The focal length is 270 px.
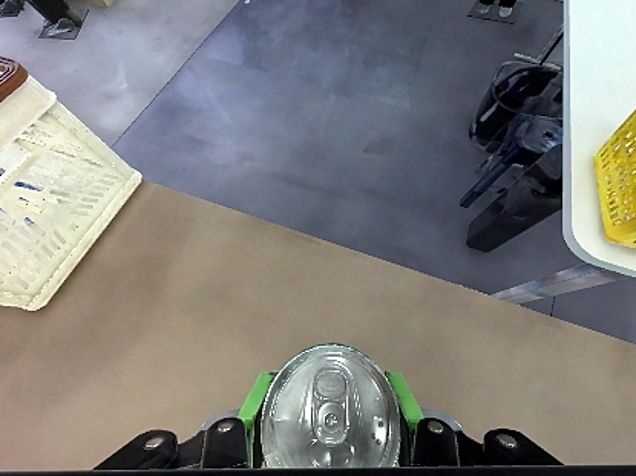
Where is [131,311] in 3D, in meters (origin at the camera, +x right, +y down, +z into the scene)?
(-0.265, 0.103, 0.399)

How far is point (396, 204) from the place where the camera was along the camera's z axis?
1429 mm

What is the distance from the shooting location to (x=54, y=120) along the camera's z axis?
34.5 cm

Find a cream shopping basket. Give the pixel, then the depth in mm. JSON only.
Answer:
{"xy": [14, 268], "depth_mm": 364}

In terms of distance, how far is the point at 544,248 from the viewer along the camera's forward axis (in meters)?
1.292

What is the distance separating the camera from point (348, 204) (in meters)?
1.444

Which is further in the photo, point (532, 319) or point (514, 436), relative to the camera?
point (532, 319)

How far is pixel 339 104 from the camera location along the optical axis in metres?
1.728

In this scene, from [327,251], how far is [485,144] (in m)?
1.563

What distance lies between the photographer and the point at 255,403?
10.3 cm

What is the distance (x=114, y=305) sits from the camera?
40.4 centimetres

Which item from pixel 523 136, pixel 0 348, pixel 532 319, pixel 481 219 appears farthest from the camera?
pixel 481 219

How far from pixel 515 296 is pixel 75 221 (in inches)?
50.18

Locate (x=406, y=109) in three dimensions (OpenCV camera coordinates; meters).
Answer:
(0.591, -0.853, 1.688)

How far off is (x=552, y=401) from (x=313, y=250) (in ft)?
1.204

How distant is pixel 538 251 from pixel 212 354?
1.561 meters

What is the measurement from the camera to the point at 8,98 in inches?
11.60

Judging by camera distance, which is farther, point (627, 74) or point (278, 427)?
point (627, 74)
